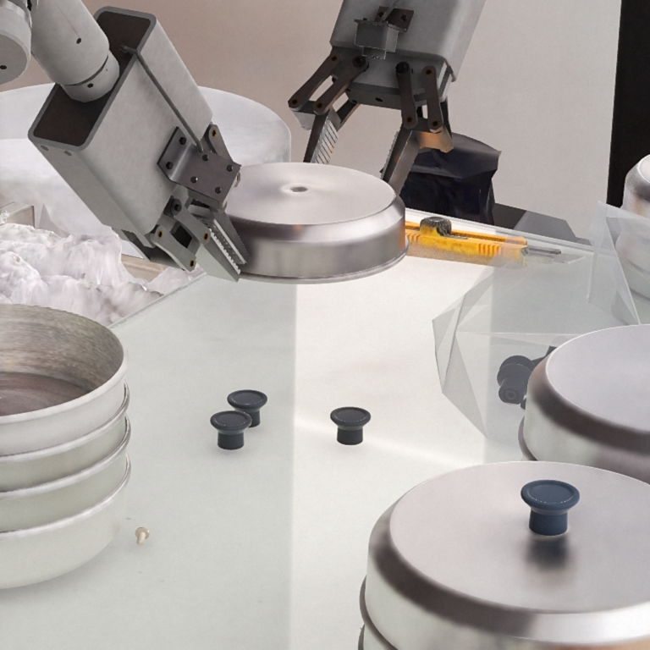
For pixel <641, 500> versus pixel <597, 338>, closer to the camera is pixel <641, 500>.
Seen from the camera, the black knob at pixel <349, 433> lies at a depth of 49.5 inches.
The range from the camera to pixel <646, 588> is 33.1 inches.
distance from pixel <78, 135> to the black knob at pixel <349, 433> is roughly 9.4 inches
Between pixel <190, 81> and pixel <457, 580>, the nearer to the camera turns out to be pixel <457, 580>.
